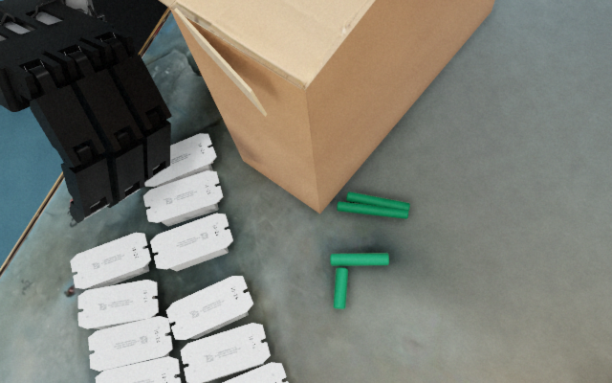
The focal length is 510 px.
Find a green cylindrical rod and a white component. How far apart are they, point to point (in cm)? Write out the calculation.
Green cylindrical rod: pixel (377, 258), depth ≈ 50.9 cm
White component: pixel (201, 193), depth ≈ 54.2 cm
Difference across the image ≈ 19.5 cm
Depth difference = 54.2 - 50.9 = 3.3 cm
Distance = sqrt(difference across the image^2 + depth difference^2) = sqrt(19.5^2 + 3.3^2) = 19.8 cm
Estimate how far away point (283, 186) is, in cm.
54.7
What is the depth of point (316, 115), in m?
0.333
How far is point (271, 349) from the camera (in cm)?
50.6
